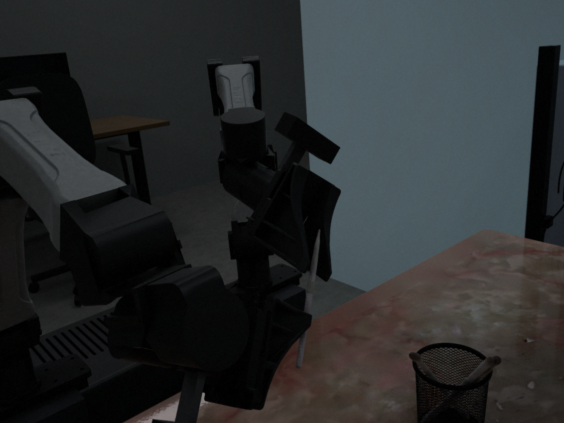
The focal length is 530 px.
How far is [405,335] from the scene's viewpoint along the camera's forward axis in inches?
33.41

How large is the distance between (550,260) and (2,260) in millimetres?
982

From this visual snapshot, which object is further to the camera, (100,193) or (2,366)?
(2,366)

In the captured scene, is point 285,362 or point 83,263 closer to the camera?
point 83,263

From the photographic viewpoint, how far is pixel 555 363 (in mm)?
752

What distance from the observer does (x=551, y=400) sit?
26.75 inches

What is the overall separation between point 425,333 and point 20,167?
0.65 m

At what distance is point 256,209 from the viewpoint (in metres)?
0.62

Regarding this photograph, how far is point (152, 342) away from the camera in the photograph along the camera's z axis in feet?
1.24

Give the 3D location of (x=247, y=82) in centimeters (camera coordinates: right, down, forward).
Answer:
(-5.7, -21.2, 86.0)

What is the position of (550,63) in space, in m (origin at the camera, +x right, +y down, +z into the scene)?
(0.606, -0.334, 1.184)

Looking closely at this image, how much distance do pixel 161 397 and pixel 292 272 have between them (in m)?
0.36

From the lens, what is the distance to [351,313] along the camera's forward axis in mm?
925

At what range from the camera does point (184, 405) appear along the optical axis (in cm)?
44.8

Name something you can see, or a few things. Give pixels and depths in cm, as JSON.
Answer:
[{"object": "white brush", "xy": [310, 281], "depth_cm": 56.9}]

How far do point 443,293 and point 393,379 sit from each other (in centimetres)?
27.8

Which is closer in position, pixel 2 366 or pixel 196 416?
pixel 196 416

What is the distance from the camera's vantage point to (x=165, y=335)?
36.5 centimetres
